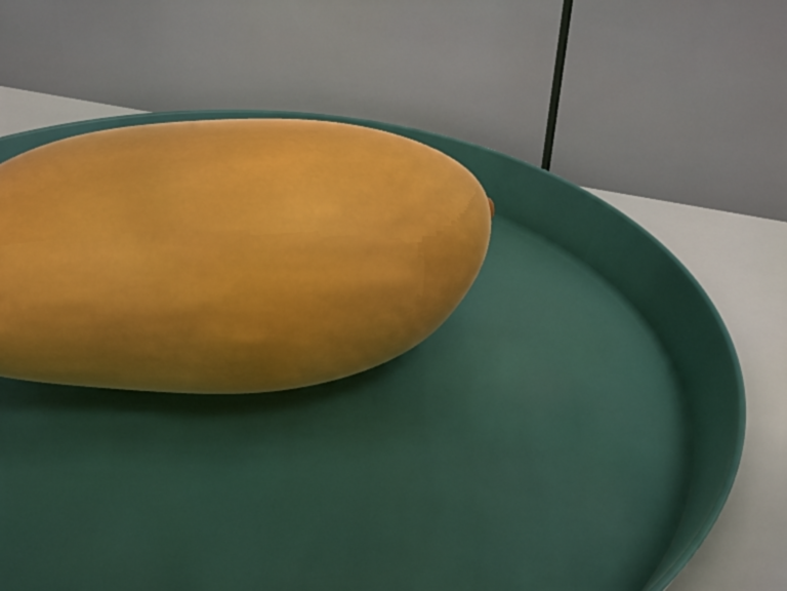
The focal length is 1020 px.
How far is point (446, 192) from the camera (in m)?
0.210
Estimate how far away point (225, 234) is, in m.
0.190
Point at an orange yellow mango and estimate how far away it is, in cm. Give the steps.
Pixel: (300, 271)
Endpoints: (246, 119), (246, 392)
Apparent span = 392 − 119 = 273 px
Actual span ≈ 5.6 cm
Distance = focal length × actual span ÷ apparent span = 1020 × 5.6 ÷ 273 = 20.9 cm
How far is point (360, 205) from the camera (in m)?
0.199
